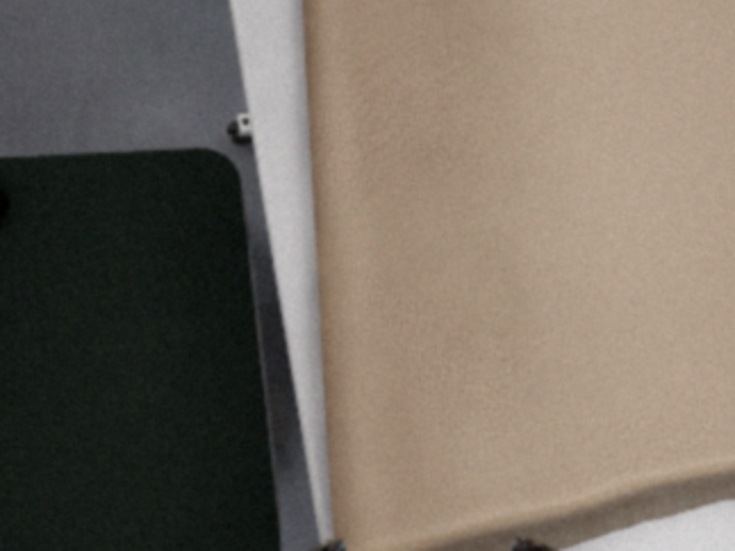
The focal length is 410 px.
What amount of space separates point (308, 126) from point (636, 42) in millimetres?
191

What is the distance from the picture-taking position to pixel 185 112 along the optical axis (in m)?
0.959

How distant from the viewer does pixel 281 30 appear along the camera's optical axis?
171mm

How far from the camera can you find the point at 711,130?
20.6 cm

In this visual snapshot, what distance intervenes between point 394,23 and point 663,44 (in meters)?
0.161

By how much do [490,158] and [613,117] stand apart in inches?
3.06

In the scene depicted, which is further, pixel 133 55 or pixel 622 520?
pixel 133 55

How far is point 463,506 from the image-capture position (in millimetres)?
144

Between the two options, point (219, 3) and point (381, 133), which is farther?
point (219, 3)

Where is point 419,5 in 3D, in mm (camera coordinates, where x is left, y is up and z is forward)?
(-25, 128, 182)

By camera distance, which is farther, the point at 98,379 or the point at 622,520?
the point at 98,379

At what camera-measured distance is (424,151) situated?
0.550 feet

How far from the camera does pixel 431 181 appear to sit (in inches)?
6.50

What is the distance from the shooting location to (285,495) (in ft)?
2.799

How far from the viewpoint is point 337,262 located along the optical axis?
0.149 m

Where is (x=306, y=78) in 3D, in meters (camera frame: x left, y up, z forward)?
(0.025, 0.084, 0.169)

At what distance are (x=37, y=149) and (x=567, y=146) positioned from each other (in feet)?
3.482

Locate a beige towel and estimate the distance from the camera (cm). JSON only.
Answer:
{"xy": [661, 165], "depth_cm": 19.4}
